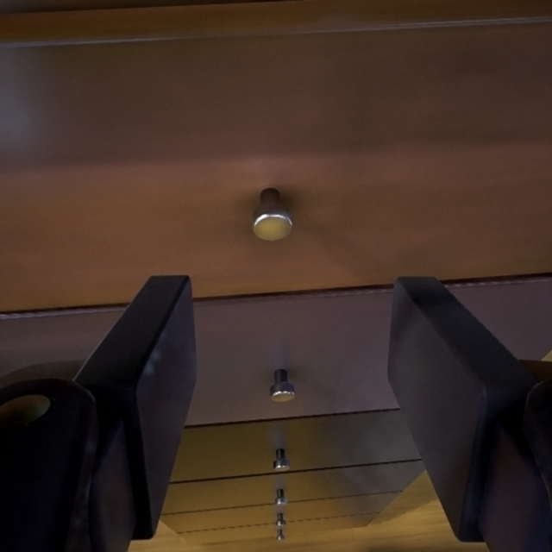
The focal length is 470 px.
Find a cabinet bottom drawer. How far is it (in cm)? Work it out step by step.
Position in the image: (336, 523)
Edges: (186, 540), (370, 522)
Size in the image = √((370 - 186)² + (540 - 522)²) = 185 px
True size ≈ 35.1 cm
Depth = focal length × true size / size in the image = 470 × 35.1 / 185 = 89.2 cm
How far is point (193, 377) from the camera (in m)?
0.085
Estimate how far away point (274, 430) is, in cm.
38.9
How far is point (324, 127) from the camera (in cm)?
14.7
